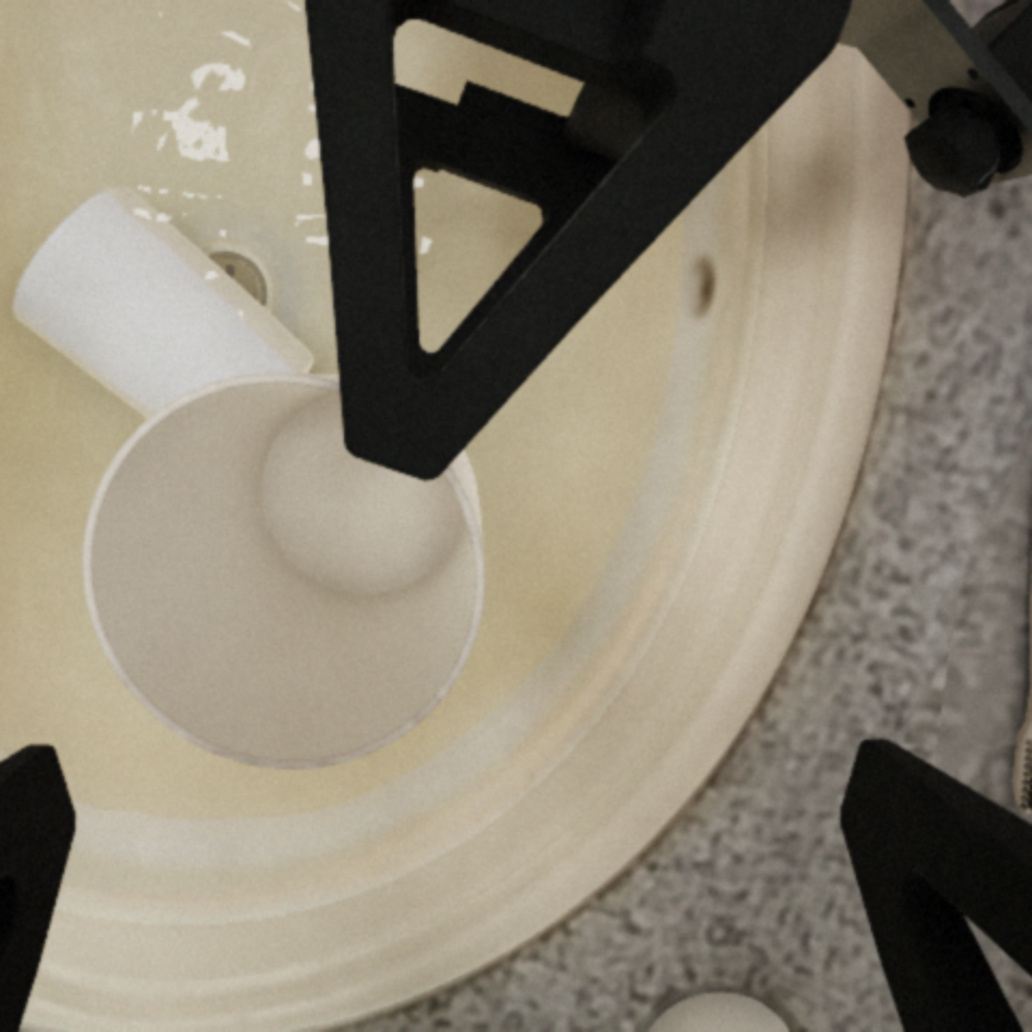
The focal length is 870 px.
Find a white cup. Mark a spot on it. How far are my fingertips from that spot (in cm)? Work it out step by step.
Where the fingertips would meet: at (455, 779), depth ≈ 10.8 cm
White cup: at (117, 263), depth ≈ 29.7 cm
Ahead = object depth - fingertip depth = 29.7 - 10.8 = 18.9 cm
Right of the fingertips ≈ -11.3 cm
Down from the fingertips ≈ -11.9 cm
Straight-line distance = sqrt(ahead^2 + right^2 + down^2) = sqrt(18.9^2 + (-11.3)^2 + (-11.9)^2) = 25.0 cm
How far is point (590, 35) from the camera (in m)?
0.11
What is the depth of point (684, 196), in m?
0.11
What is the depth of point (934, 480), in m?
0.28
